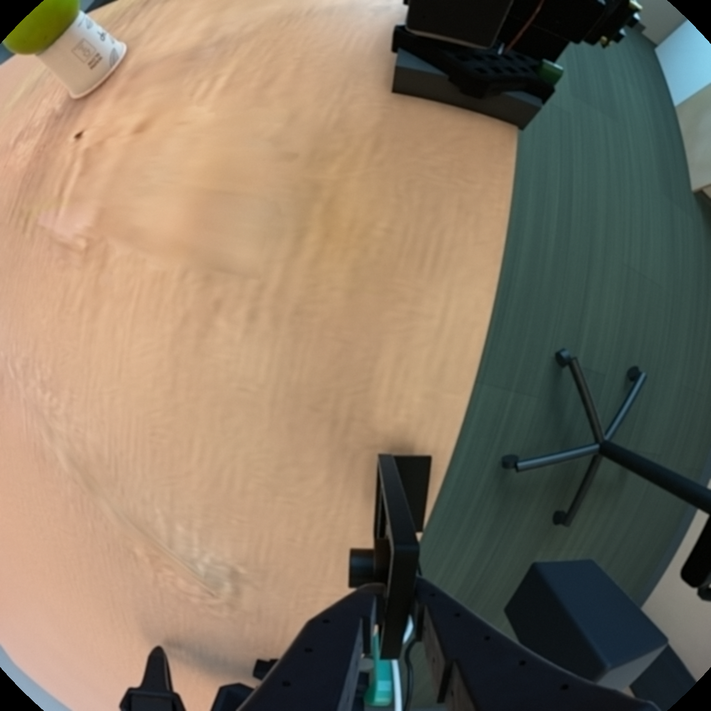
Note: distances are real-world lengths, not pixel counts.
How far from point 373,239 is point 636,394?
1123mm

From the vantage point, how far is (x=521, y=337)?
875 millimetres

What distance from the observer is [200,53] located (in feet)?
0.439

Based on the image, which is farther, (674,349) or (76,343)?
(674,349)

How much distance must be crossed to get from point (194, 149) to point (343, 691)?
0.218m

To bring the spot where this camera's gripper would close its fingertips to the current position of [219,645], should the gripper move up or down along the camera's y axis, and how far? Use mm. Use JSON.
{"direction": "down", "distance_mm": 159}

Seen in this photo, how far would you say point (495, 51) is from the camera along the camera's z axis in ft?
0.333

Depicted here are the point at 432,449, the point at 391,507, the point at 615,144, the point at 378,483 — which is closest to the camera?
the point at 391,507

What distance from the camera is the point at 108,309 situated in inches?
5.79

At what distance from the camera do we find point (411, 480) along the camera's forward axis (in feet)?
0.425

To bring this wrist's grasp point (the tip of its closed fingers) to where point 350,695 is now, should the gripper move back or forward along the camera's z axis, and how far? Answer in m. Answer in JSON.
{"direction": "back", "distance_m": 0.038}

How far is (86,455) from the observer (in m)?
0.154

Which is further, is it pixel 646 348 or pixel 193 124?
pixel 646 348

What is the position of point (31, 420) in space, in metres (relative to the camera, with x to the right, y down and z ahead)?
(-0.241, 0.048, 0.154)

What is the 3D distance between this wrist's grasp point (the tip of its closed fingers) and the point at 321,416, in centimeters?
8.3

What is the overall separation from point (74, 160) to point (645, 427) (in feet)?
5.187

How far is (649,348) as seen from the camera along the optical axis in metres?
0.870

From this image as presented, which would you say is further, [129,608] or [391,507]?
[129,608]

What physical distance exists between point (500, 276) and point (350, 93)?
845mm

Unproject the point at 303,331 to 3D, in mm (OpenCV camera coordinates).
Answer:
(-24, -11, 147)

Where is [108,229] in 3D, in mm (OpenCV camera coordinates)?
(-146, -75, 144)

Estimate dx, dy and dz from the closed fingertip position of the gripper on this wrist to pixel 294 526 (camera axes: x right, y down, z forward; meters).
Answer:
(-0.031, 0.027, 0.079)

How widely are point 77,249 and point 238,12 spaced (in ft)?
0.669

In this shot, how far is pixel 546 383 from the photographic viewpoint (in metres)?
0.884

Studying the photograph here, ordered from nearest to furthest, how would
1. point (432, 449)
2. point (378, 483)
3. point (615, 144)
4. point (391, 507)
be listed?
1. point (391, 507)
2. point (378, 483)
3. point (432, 449)
4. point (615, 144)

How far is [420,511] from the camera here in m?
0.130

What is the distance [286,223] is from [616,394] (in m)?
1.222
